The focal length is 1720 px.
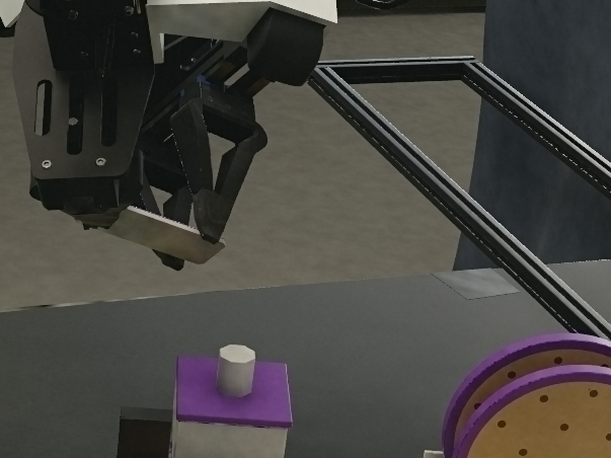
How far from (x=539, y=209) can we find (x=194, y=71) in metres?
0.910

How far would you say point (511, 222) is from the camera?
188.6 centimetres

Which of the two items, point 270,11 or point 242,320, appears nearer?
point 270,11

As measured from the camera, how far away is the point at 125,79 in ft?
2.582

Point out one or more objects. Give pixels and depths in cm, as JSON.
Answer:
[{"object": "purple white carton", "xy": [263, 398], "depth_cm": 78.6}]

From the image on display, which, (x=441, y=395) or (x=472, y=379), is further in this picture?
(x=441, y=395)

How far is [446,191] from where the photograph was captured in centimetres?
150.9

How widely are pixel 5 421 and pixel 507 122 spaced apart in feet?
2.909

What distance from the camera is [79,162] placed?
0.761 meters

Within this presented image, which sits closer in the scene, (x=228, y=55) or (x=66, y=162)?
(x=66, y=162)

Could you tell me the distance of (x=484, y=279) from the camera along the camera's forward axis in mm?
1400

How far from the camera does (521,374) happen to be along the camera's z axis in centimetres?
82.3

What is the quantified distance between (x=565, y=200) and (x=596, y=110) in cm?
10.9

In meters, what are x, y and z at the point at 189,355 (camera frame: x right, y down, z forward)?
(-0.083, 0.090, 1.234)

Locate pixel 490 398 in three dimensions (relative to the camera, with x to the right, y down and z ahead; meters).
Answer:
(0.085, 0.078, 0.798)

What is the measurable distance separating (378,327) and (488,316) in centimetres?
9.5

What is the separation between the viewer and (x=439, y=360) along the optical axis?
4.173 ft

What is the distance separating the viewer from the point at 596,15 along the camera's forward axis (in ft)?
5.477
